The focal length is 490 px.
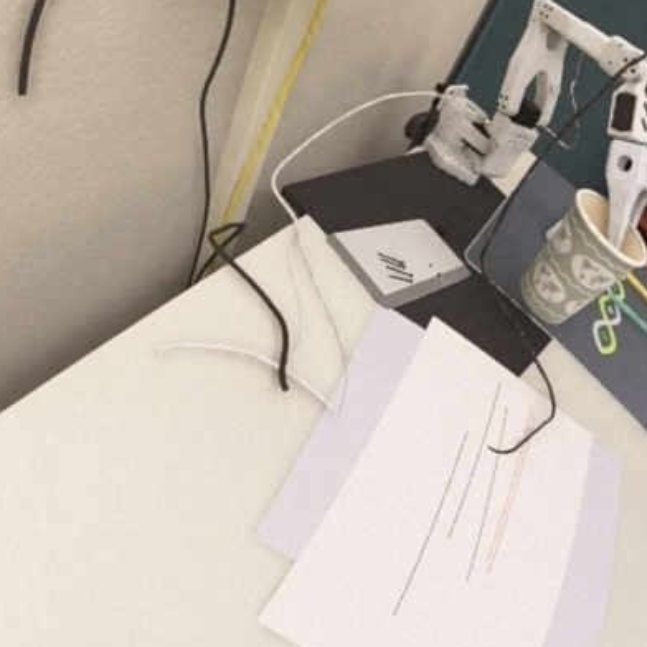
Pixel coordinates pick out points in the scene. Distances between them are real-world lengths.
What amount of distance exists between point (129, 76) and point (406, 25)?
1.306ft

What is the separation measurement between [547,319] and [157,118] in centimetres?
36.1

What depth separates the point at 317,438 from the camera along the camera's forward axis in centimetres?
31.4

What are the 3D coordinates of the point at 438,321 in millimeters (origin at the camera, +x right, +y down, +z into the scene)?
(99, -1, 418)

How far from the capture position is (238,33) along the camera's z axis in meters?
0.307

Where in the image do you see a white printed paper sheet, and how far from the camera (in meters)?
(425, 560), 0.291 meters

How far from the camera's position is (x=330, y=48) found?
424 millimetres

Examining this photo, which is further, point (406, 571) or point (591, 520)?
point (591, 520)

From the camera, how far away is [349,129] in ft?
2.012

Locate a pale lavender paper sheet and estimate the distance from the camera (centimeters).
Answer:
(316, 477), 29.8 centimeters

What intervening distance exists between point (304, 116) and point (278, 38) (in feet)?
0.560

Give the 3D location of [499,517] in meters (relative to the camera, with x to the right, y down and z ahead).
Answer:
(0.131, 0.141, 0.328)

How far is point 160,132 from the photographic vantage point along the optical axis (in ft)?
1.063

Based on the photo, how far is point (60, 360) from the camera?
434 millimetres

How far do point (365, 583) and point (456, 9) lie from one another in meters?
0.707

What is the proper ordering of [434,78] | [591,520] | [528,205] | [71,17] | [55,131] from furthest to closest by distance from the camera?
[434,78] > [528,205] > [591,520] > [55,131] > [71,17]

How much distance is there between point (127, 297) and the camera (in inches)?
18.18

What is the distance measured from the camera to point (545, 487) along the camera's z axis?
1.177 feet

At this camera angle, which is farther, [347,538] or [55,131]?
[347,538]
